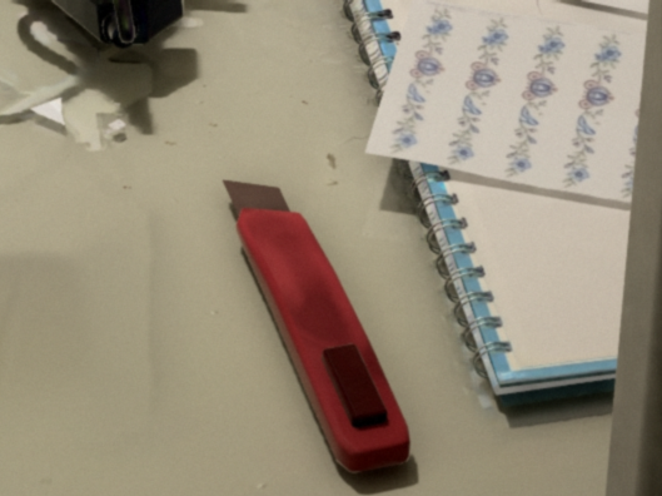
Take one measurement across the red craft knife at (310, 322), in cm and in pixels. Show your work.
True size ≈ 2.6 cm
Opposite edges: (281, 335), (351, 304)
Size in pixels = sqrt((351 - 281)^2 + (335 - 304)^2) = 77 px
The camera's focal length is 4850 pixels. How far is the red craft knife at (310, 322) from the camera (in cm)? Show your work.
Depth = focal length * true size / size in pixels = 4850 * 2.6 / 77 = 163.8 cm
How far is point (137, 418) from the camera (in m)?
1.629
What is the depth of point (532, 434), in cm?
162.8
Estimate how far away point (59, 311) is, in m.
1.667
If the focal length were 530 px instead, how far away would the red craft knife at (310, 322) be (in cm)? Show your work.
Depth = focal length * true size / size in pixels = 530 * 2.6 / 77 = 17.9 cm
